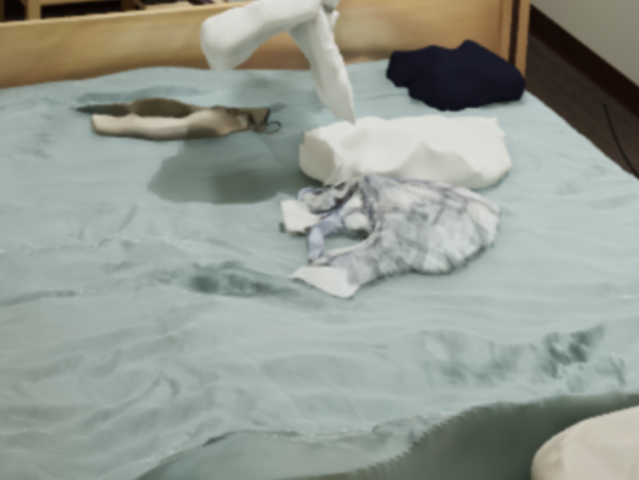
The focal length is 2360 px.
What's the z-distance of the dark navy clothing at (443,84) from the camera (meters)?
roughly 4.86 meters
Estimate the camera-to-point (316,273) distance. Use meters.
roughly 4.14 meters
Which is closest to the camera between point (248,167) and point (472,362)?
point (472,362)
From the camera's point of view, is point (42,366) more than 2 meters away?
yes
